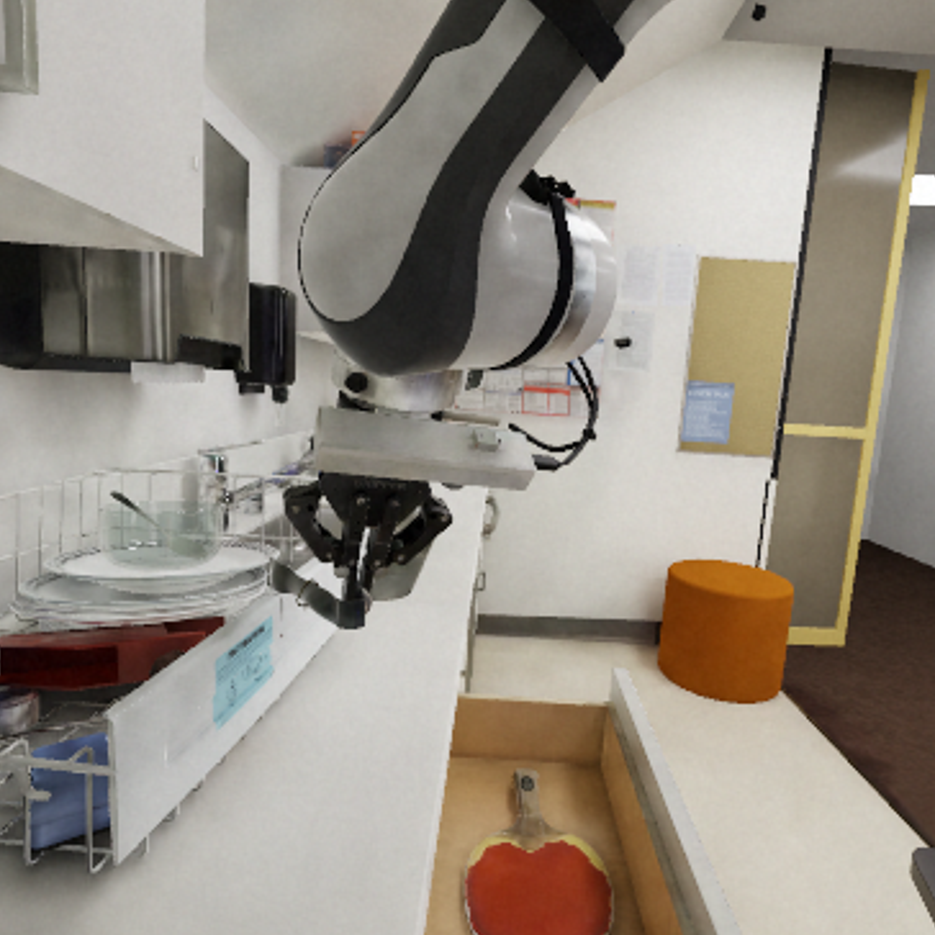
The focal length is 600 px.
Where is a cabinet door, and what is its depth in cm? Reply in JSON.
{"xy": [80, 39], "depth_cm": 46.2}
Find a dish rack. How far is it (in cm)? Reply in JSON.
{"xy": [175, 720], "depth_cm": 42.7}
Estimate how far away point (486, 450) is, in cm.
37.0
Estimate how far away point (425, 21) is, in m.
1.451
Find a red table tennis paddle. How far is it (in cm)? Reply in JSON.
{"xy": [512, 910], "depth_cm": 57.9}
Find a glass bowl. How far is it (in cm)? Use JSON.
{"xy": [142, 533], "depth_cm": 72.6}
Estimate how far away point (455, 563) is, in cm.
117.4
